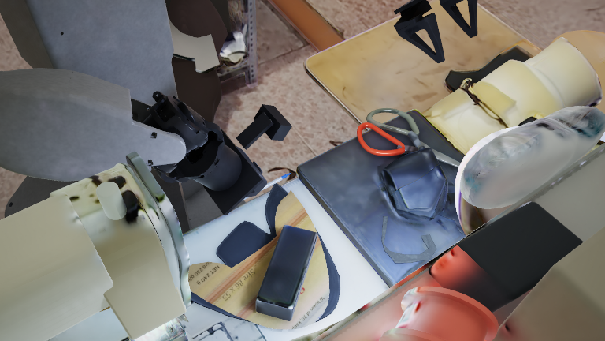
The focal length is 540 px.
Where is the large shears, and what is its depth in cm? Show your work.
Pixel: (409, 118)
Edges: (357, 136), (417, 127)
Apparent size = √((417 − 357)² + (136 − 127)²) = 61 px
Real size ≈ 11.1 cm
Distance from the camera = focal length × real size ÷ apparent size = 540 × 11.1 ÷ 61 = 98.3 cm
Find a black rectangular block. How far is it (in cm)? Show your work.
Pixel: (295, 247)
Edges: (271, 316), (300, 228)
Apparent size = √((300 − 271)² + (316 − 228)²) = 93 px
Real size ≈ 13.2 cm
Distance from the camera = focal length × real size ÷ apparent size = 540 × 13.2 ÷ 93 = 76.6 cm
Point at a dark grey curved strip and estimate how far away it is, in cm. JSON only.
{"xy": [431, 252], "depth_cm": 81.9}
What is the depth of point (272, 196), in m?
0.89
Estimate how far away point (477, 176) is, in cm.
33.4
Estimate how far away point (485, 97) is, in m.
1.09
